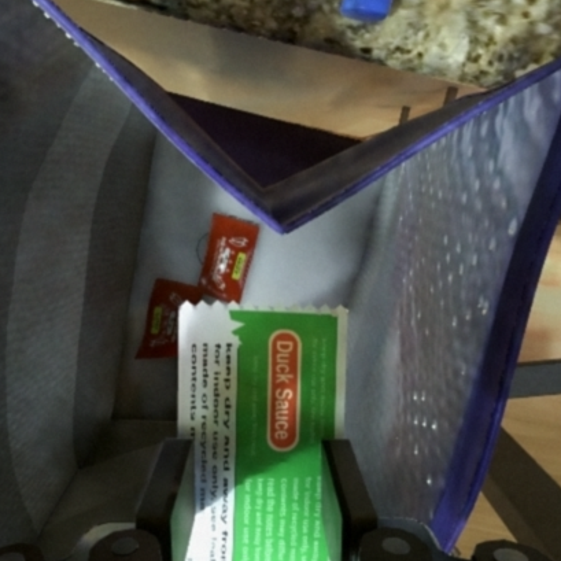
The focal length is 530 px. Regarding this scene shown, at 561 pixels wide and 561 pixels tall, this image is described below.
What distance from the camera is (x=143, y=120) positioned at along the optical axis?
435 mm

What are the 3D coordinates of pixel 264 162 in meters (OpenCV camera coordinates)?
(-0.014, -0.092, 0.435)

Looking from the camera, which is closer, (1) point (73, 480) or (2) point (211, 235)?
(1) point (73, 480)

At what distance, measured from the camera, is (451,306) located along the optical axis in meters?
0.20

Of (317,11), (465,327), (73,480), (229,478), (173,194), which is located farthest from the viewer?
(173,194)

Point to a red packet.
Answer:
[237,240]

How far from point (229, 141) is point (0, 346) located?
239 millimetres

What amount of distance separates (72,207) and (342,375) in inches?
11.32

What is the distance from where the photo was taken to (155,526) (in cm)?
9.7

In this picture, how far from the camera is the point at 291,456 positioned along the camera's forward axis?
132 mm

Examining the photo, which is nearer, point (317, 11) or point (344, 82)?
point (317, 11)

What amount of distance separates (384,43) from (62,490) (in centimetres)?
39.0

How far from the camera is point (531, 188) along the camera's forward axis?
16.3 cm

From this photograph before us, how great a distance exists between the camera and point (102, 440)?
19.31 inches

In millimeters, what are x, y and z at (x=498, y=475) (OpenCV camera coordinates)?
(326, 294, 773)

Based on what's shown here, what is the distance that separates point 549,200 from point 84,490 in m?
0.38

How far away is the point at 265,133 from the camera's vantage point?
1.534 ft

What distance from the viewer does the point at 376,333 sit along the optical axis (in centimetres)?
34.4
